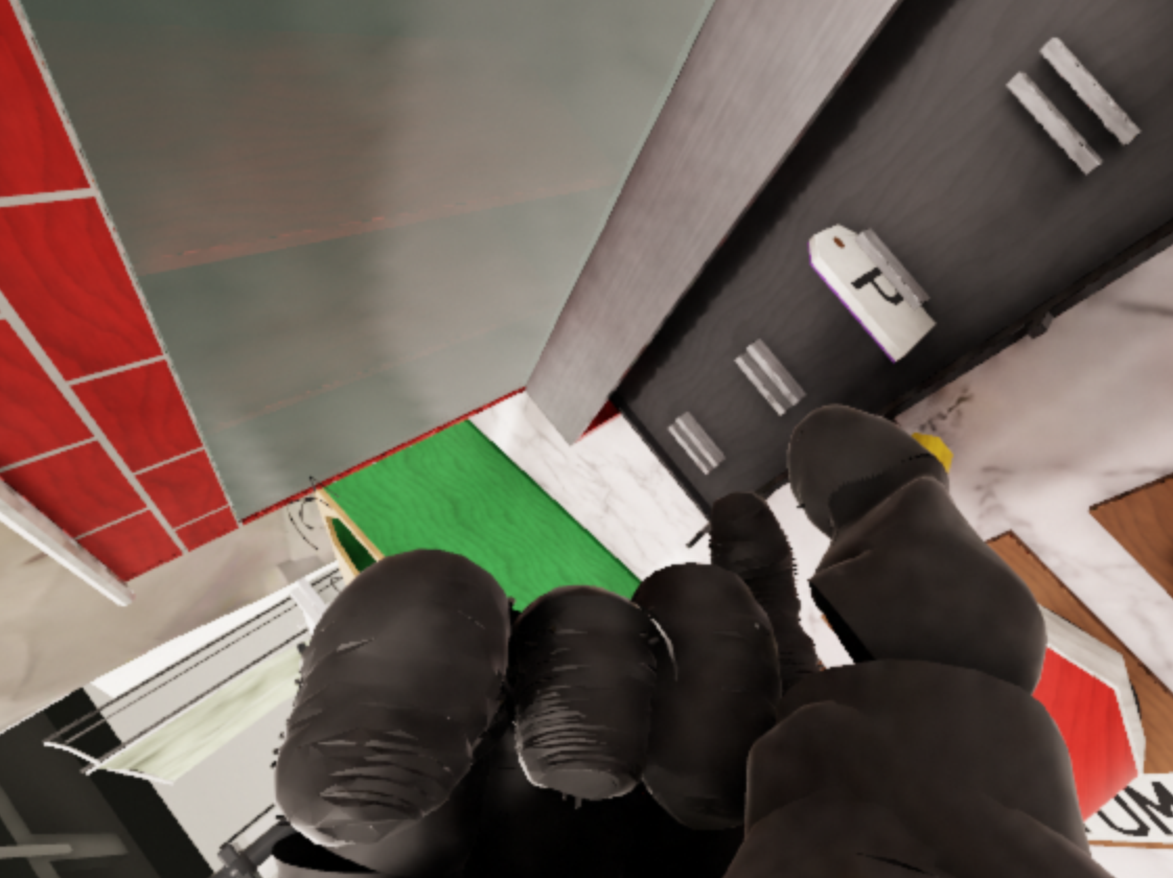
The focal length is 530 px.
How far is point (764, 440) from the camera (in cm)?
25.8
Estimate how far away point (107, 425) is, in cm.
12.3
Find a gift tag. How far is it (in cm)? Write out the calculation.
Position in the image: (847, 256)
Opposite edges: (816, 234), (915, 344)
Size in the image = sqrt((915 - 816)^2 + (344 - 234)^2) = 148 px
Actual size ≈ 4.8 cm
Depth = focal length * actual size / size in the image = 530 * 4.8 / 148 = 17.2 cm
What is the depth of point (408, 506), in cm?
39.3
